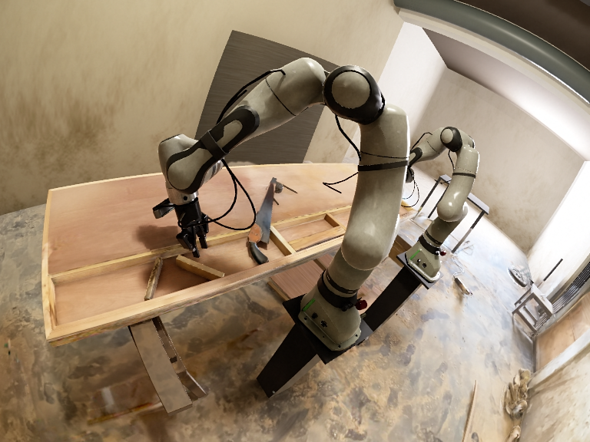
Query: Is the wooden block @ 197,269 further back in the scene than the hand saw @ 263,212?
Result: No.
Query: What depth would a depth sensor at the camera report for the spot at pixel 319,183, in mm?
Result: 1531 mm.
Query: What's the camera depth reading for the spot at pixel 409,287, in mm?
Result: 1225 mm.
